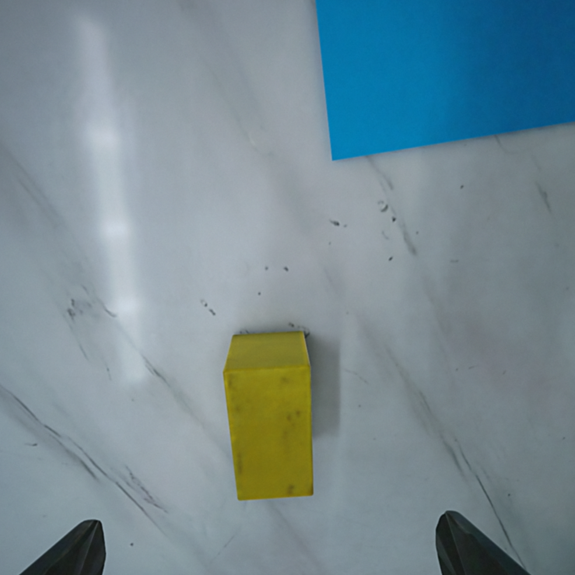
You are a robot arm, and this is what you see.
### Estimate how far from the lens the surface at 301,35 is. (Unit: inches)
Roughly 4.3 inches.

### Estimate how far from the lens the surface at 182,333 is. (Unit: inches)
Roughly 5.4 inches.

### Estimate how far from the lens the yellow box near 271,432 is. (Unit: inches)
Roughly 4.7 inches.

### Estimate how far from the lens the surface at 148,109 is. (Unit: inches)
Roughly 4.4 inches.

### Estimate how far from the lens the surface at 556,218 is. (Unit: inches)
Roughly 5.1 inches.

### Estimate how far from the lens the surface at 235,420 is. (Unit: inches)
Roughly 4.6 inches.

### If I'm looking through this camera, how far away is the surface at 14,288 (inches)?
It's 5.1 inches away.

